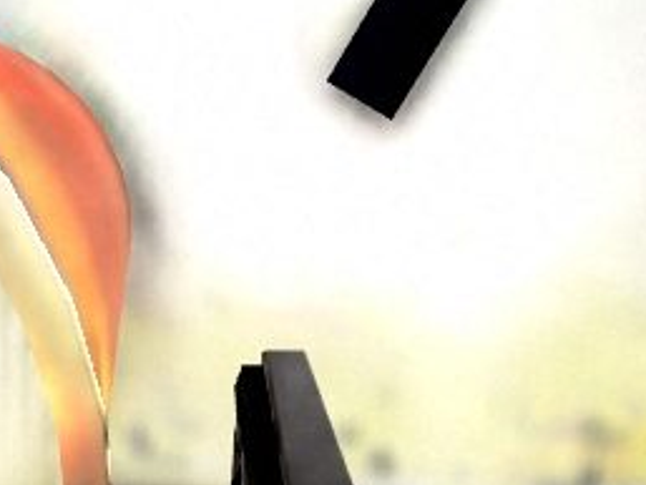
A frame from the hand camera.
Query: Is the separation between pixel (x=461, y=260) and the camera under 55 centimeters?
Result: yes
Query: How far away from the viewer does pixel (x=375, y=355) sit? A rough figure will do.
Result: 22 centimeters, roughly.
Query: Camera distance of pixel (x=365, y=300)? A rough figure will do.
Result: It's about 22 centimeters away.
